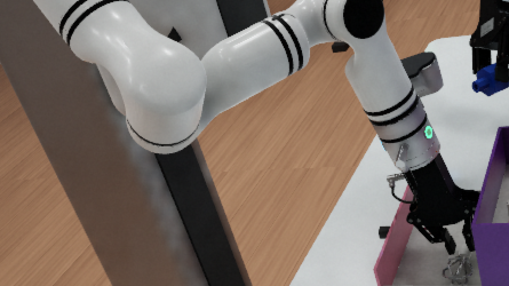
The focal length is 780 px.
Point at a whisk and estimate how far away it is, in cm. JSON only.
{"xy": [463, 254], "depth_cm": 94.5}
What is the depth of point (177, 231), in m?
1.16
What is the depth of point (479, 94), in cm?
134.5
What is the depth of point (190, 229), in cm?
118.8
